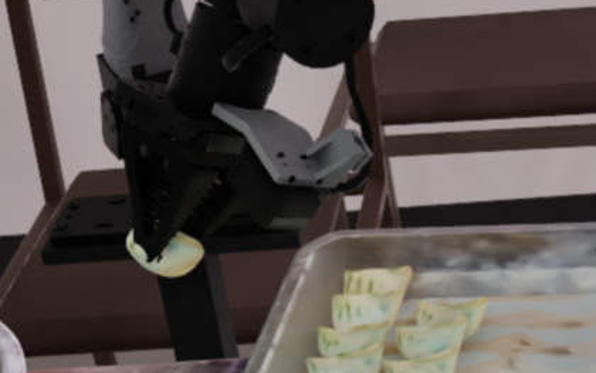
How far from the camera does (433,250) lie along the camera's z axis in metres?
1.151

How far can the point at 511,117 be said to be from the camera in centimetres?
194.1

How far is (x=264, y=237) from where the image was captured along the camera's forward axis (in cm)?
124.9

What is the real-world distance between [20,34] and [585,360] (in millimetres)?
1001

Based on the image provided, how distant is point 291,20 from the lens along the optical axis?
0.830 meters

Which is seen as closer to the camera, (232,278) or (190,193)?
(190,193)

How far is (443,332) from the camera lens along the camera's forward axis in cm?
106.2

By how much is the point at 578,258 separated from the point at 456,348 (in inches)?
5.38

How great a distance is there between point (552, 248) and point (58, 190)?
36.11 inches

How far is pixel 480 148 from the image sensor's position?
6.339 ft

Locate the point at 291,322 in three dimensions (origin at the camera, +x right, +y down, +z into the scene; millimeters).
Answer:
(-4, 92, 1082)

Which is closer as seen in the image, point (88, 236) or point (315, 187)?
point (315, 187)

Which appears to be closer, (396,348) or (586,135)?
(396,348)

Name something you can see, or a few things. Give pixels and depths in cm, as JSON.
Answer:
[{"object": "chair", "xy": [564, 51], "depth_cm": 200.1}, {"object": "dumpling", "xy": [188, 248], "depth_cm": 94.9}]

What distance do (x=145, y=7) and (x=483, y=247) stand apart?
29.8 centimetres

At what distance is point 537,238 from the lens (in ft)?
3.714

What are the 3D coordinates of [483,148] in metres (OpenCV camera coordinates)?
(0.224, -0.047, 1.931)

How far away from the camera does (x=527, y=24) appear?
2.104 metres
